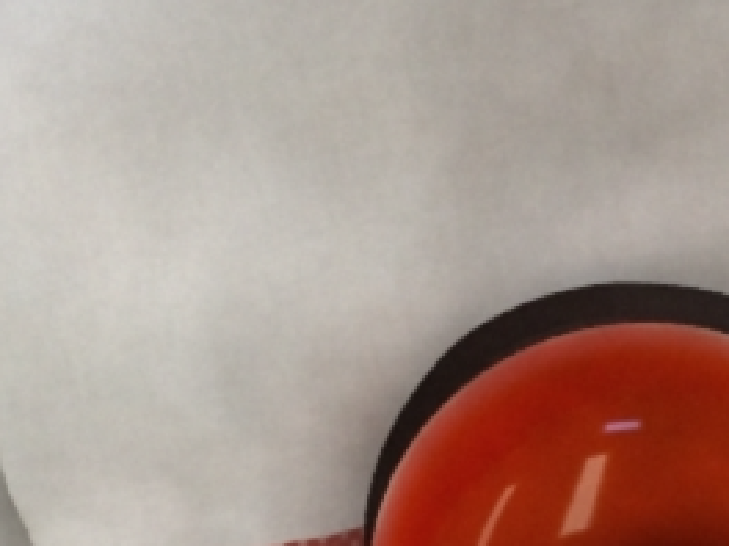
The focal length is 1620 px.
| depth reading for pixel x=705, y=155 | 19.9cm. |
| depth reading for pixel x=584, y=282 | 20.2cm. |
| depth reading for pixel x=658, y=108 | 19.8cm. |
